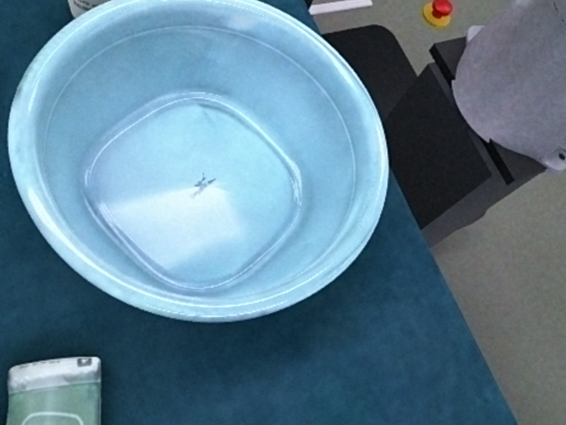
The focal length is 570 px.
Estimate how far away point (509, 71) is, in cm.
53.6
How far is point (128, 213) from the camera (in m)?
0.451
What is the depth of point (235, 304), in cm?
35.1
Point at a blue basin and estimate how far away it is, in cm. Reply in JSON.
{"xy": [262, 183], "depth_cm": 49.4}
